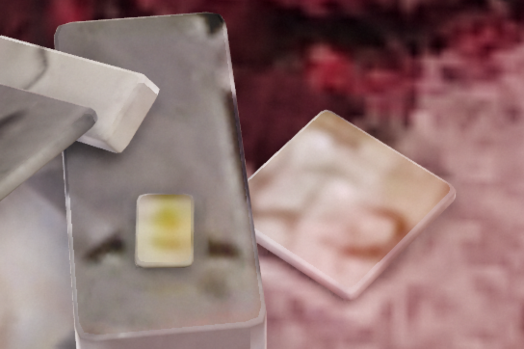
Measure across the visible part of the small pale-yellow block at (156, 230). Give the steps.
Physical span ≈ 2.6 cm
Opposite edges: (136, 230), (193, 230)
Apparent span = 193 − 136 = 57 px
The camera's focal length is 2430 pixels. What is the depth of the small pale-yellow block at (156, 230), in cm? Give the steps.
Depth = focal length × physical span ÷ apparent span = 2430 × 2.6 ÷ 57 = 110.8 cm
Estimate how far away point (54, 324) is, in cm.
114.0
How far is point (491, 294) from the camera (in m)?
1.173
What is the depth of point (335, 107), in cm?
124.8
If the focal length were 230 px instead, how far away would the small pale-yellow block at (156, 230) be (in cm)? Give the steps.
Depth = focal length × physical span ÷ apparent span = 230 × 2.6 ÷ 57 = 10.5 cm
